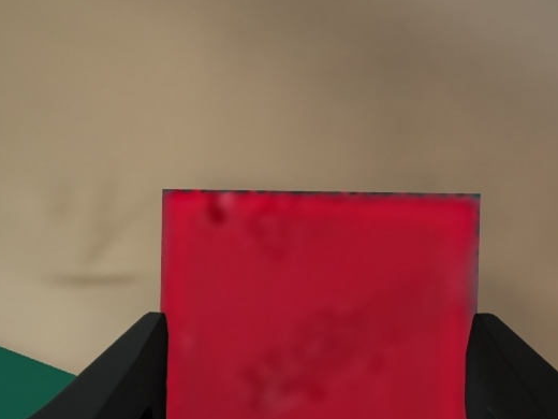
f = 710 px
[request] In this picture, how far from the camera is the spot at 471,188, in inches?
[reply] 6.2 in
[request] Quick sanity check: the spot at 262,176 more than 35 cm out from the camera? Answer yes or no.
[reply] no
